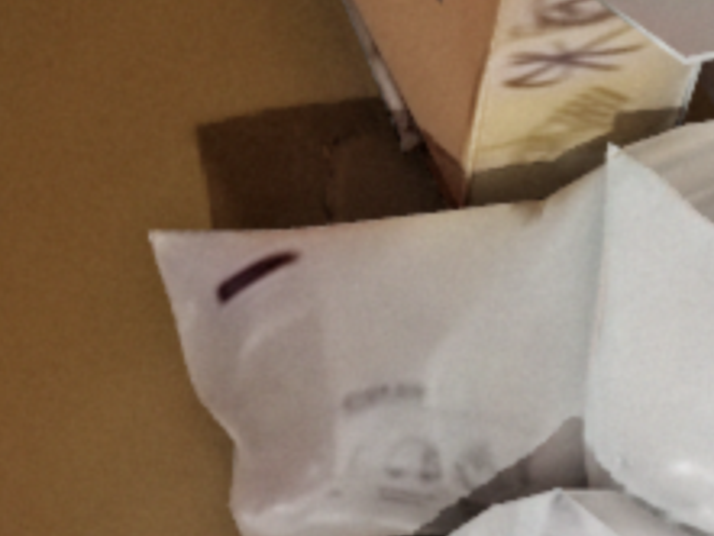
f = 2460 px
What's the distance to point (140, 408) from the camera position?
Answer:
674 mm
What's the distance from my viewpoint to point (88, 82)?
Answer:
712 mm
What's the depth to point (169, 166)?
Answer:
701 mm
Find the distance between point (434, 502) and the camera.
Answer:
626 mm
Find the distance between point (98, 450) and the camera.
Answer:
669 mm
